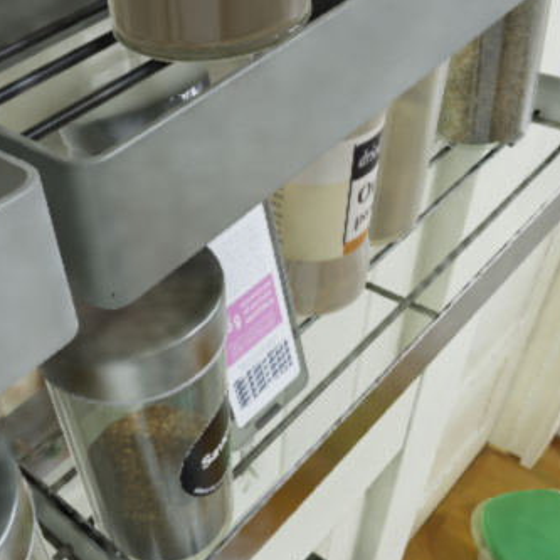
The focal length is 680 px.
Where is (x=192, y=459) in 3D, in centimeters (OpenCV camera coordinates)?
(-2.1, 4.2, 15.6)

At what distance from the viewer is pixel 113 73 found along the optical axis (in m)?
0.196

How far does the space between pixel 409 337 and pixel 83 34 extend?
392 millimetres

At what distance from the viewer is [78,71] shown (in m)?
0.185

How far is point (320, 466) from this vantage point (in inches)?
8.39

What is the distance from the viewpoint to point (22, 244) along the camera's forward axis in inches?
3.08

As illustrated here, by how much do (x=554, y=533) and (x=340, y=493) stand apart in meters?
1.221

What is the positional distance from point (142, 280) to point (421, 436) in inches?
22.19

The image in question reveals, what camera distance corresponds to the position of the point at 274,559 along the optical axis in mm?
452

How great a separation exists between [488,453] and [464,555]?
0.324 metres

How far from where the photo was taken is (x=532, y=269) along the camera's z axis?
1417 mm

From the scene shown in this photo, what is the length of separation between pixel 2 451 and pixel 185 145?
0.060 m

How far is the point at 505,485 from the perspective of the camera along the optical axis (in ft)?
6.073

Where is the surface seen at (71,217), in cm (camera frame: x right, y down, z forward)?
(-2.8, -0.8, 9.0)

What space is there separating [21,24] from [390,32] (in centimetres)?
8.6

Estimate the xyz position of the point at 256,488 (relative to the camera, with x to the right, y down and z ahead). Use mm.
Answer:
(-15, 127, 412)

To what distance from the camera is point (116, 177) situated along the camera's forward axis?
0.088 m

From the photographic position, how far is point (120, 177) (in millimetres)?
88
